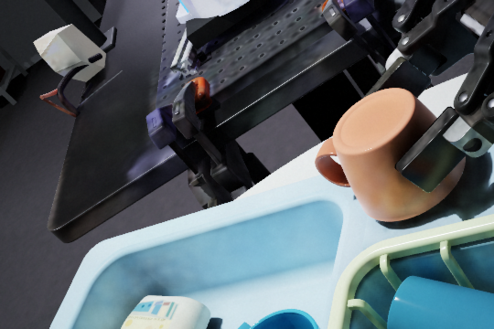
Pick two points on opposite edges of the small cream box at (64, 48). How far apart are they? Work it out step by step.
Actual size ≈ 9.0 cm
Endpoints: (47, 33), (94, 74)
Apparent size = √((94 − 47)² + (74 − 33)²) = 62 px
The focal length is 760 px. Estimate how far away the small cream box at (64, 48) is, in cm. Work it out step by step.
Depth = focal length × actual size ÷ apparent size = 760 × 9.0 ÷ 62 = 110.3 cm
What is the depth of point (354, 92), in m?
1.069
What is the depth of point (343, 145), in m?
0.364
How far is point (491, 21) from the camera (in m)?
0.333
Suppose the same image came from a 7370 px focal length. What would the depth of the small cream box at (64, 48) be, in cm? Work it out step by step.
Depth = focal length × actual size ÷ apparent size = 7370 × 9.0 ÷ 62 = 1069.8 cm
